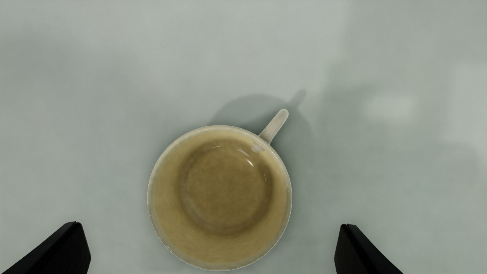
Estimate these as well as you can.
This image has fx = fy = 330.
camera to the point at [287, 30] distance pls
Roughly 6.5 in.
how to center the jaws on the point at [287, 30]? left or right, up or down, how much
1.3 in right, 2.4 in up.
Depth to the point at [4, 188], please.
Roughly 6.5 in.
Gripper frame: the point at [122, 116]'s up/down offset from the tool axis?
0.9 in up.
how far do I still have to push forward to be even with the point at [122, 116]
Roughly 2.4 in.
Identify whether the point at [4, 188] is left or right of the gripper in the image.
Left.
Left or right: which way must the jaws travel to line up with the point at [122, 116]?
Left.
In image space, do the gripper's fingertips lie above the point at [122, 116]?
No.
